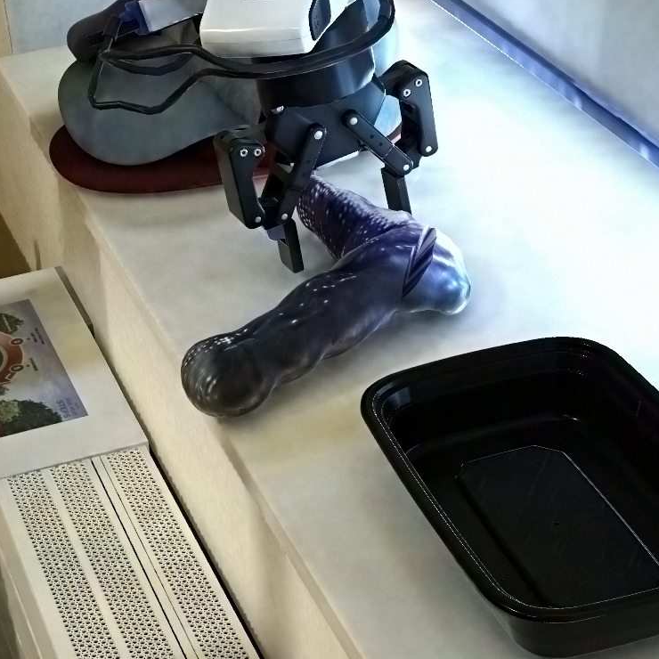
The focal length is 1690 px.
From the viewpoint of this photo, the spot at pixel [441, 69] is 140.5 centimeters away.
For the spot at pixel [630, 126] versus the spot at pixel [615, 427], the deeper object is the spot at pixel [630, 126].
Given the spot at pixel [560, 574] and the spot at pixel [375, 232], the farther one from the lens is the spot at pixel [375, 232].
Depth comparison of the spot at pixel [432, 296] and the black tray seen at [569, 500]: the farther is the spot at pixel [432, 296].
The spot at pixel [6, 402] lies at roughly 131.2 centimeters from the camera.
